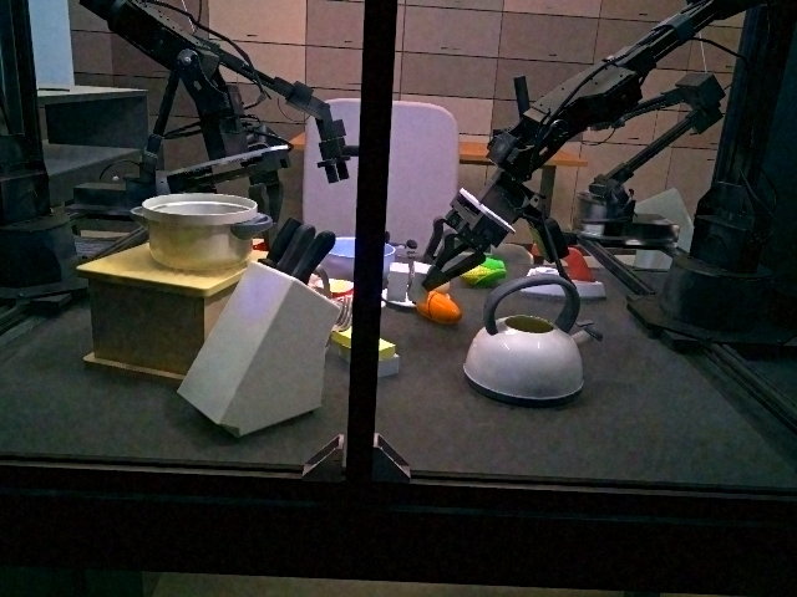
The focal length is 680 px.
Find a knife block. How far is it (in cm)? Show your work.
Pixel: (237, 388)
Edges: (230, 432), (311, 288)
Apparent size = sqrt((311 - 230)**2 + (432 - 288)**2) = 165 px
True size ~ 14.2 cm
Distance = focal length * true size / apparent size = 680 * 14.2 / 165 = 58.5 cm
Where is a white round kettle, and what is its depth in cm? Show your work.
Pixel: (514, 367)
Edges: (514, 406), (558, 276)
Apparent size = sqrt((558 - 514)**2 + (406 - 276)**2) = 137 px
True size ~ 14.1 cm
Distance = focal length * true size / apparent size = 680 * 14.1 / 137 = 70.0 cm
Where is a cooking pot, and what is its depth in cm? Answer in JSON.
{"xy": [193, 230], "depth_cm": 66.4}
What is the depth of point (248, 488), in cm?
51.6
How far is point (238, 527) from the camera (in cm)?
51.3
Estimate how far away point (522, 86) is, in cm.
129.8
